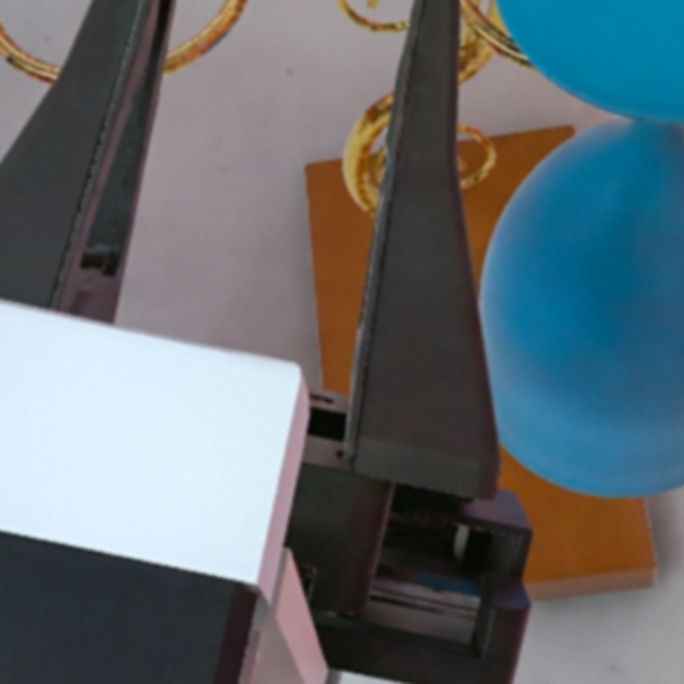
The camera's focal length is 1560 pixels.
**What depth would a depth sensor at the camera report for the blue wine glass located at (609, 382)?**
38.8 centimetres

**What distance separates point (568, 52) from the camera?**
30.6 centimetres

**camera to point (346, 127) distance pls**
73.1 centimetres

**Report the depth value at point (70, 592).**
12.9 centimetres

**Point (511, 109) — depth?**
72.3 centimetres

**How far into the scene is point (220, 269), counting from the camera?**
69.9 centimetres

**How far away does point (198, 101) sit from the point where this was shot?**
75.2 centimetres

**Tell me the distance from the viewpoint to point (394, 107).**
21.1 centimetres

